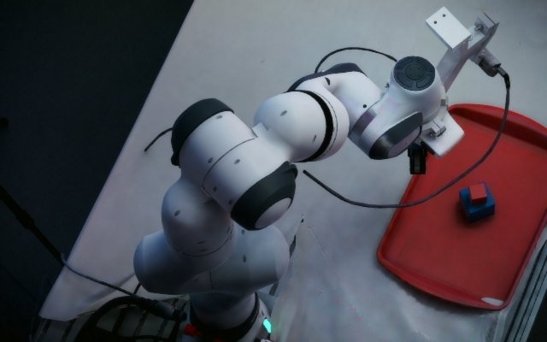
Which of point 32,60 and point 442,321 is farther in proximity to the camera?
point 32,60

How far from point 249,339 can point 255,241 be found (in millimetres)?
309

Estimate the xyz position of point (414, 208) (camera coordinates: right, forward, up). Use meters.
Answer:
(0.259, 3.699, -0.069)

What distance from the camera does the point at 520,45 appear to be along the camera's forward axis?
3821 millimetres

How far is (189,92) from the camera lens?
3.837m

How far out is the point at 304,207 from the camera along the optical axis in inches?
146.48

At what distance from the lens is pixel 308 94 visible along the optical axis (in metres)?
3.070

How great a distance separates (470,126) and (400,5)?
0.962ft

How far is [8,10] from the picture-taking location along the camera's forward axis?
15.769 ft

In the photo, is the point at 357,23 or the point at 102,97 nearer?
the point at 357,23

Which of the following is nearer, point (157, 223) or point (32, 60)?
point (157, 223)

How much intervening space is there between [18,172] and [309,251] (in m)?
1.162

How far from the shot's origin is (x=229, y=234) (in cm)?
311.9

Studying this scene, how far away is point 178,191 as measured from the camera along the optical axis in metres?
3.042

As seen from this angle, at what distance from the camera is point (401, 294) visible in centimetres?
362.6

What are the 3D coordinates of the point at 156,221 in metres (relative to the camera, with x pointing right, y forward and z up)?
(-0.217, 3.734, -0.095)

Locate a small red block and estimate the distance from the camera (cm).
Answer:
[476,196], 361.3 cm

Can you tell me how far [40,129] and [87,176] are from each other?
16.9 centimetres
